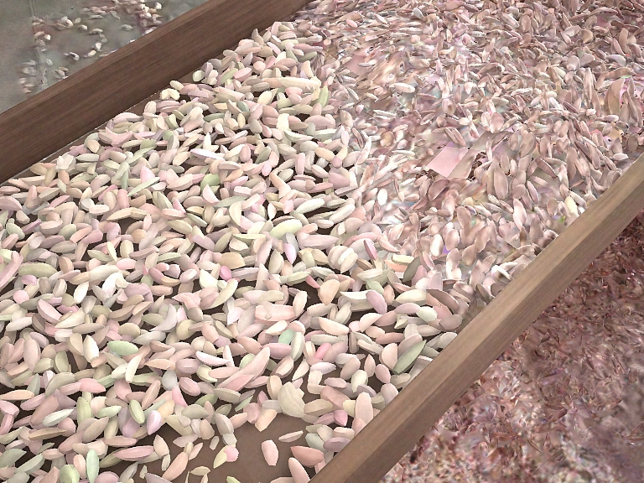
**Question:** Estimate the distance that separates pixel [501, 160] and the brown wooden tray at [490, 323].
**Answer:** Roughly 0.220 m.

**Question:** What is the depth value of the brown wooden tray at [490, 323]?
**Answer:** The depth is 0.475 m.

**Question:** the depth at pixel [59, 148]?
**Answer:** I'd say 0.743 m.

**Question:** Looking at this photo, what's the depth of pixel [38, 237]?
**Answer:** It's roughly 0.650 m from the lens.

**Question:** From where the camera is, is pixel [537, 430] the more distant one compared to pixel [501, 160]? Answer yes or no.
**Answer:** yes

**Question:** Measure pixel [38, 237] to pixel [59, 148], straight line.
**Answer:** It's about 0.136 m.

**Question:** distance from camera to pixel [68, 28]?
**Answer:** 1.586 m or so.

